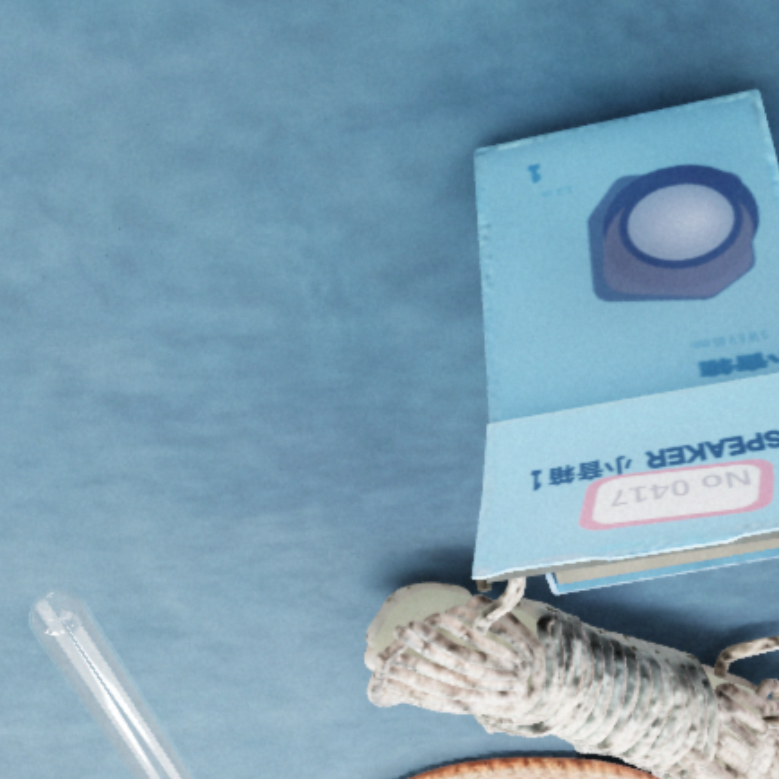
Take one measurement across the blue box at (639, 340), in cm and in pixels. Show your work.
True size ≈ 10.7 cm
Opposite edges: (593, 123), (689, 572)
Size in pixels = √((689 − 593)² + (572 − 123)²) = 459 px
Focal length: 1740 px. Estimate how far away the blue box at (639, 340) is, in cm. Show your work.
Distance = focal length × true size / size in pixels = 1740 × 10.7 / 459 = 40.6 cm
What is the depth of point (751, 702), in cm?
59.8
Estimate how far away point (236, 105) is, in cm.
40.6
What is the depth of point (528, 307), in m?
0.380
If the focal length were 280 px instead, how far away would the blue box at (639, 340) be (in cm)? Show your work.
Distance = focal length × true size / size in pixels = 280 × 10.7 / 459 = 6.5 cm
